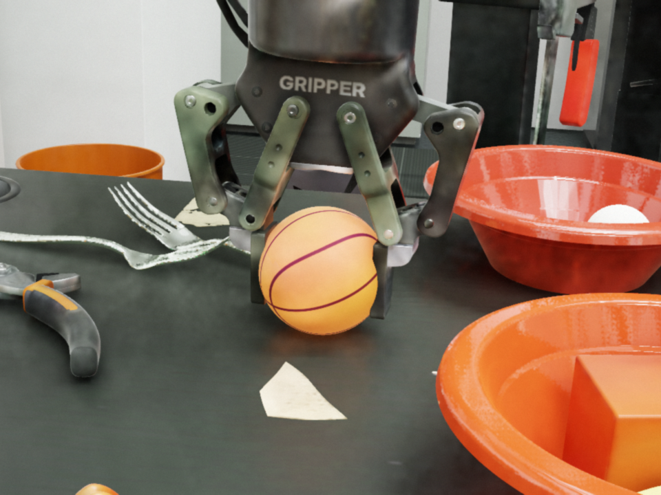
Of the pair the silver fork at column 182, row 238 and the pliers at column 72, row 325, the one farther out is the silver fork.
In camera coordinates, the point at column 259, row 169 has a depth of 17.8 inches.
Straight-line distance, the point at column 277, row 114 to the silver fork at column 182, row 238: 6.7 inches.
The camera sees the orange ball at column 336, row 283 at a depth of 17.7 inches.
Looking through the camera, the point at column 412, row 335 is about 19.2 inches away.
